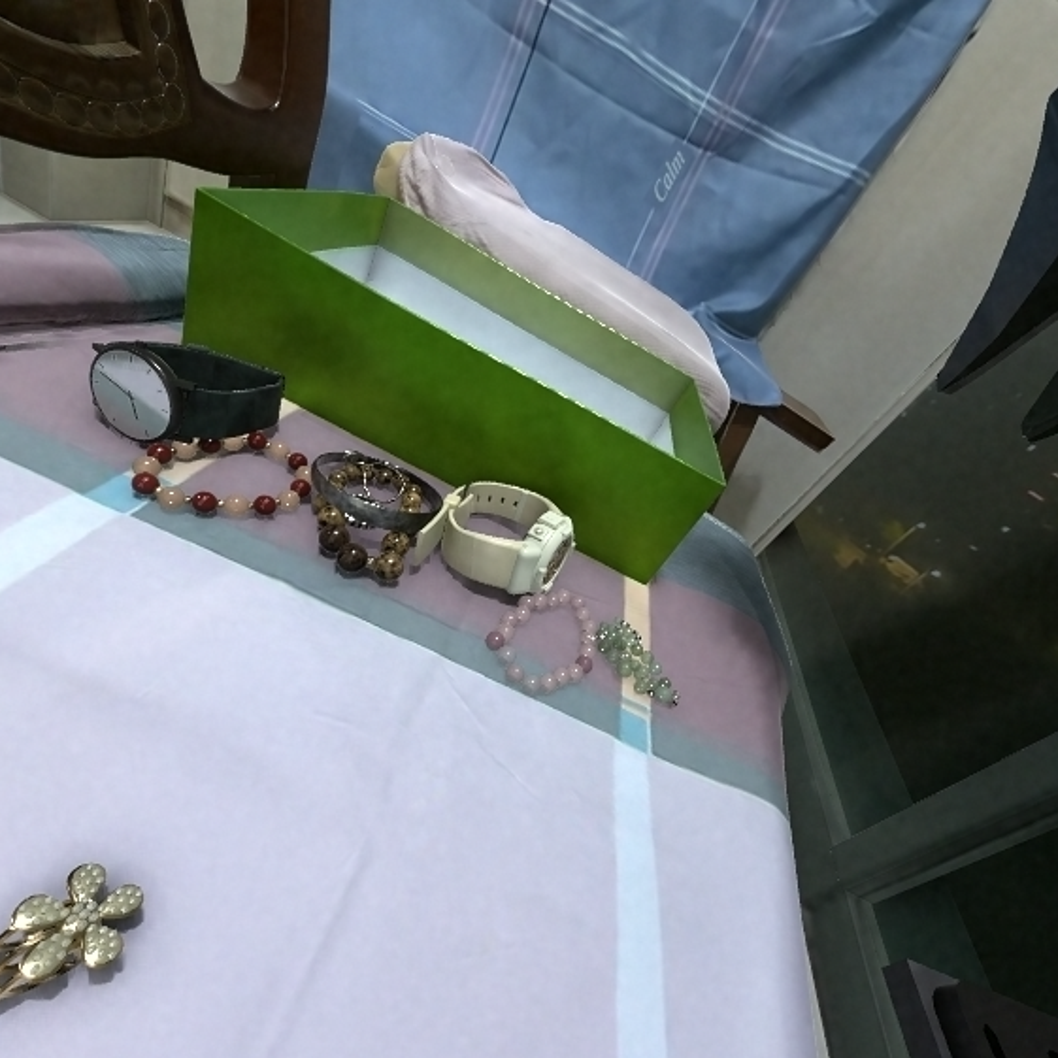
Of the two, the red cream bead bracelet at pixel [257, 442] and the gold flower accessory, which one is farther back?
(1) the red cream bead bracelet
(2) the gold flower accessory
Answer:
1
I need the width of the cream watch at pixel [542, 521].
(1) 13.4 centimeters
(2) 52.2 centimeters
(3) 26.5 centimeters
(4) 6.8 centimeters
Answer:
4
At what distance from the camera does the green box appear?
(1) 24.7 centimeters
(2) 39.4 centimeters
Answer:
1
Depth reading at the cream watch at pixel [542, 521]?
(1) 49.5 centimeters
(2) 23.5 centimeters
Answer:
2
